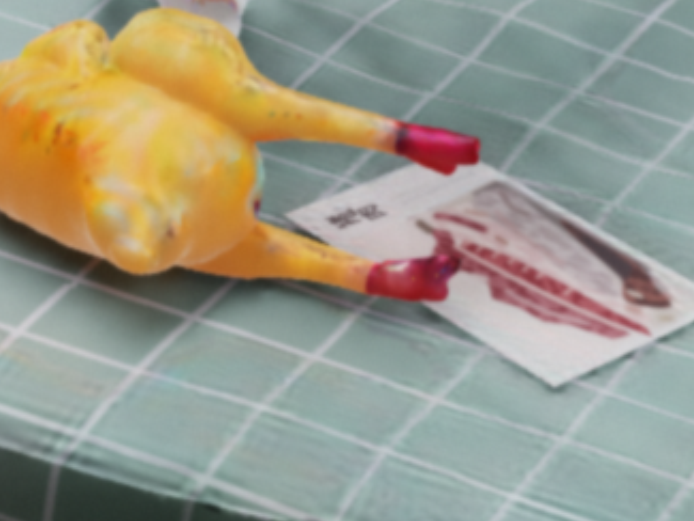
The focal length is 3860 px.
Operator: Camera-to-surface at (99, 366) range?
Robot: Somewhere near 133cm.
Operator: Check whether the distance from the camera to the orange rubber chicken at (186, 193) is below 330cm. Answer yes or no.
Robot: yes
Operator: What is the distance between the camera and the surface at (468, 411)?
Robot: Looks like 132cm.
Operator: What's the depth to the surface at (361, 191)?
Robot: It's roughly 144cm from the lens.
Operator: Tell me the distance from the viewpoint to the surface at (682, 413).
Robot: It's roughly 133cm from the lens.
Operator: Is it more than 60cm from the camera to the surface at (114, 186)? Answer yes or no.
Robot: yes
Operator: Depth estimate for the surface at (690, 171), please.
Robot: 147cm or so.
